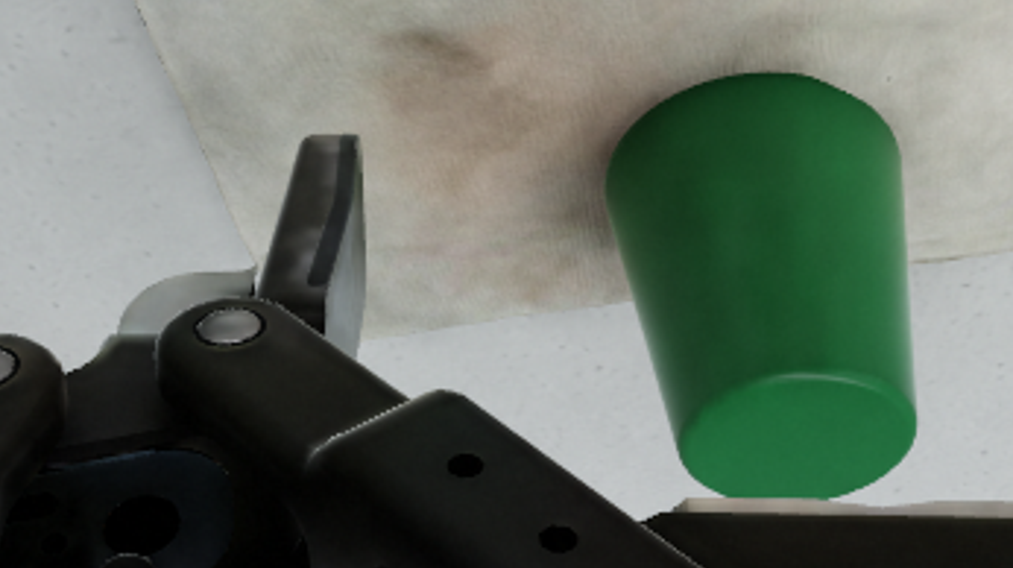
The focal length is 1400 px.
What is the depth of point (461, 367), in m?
0.433
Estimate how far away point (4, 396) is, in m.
0.104
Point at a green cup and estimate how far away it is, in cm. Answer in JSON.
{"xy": [812, 247], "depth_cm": 31.2}
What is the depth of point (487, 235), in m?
0.387
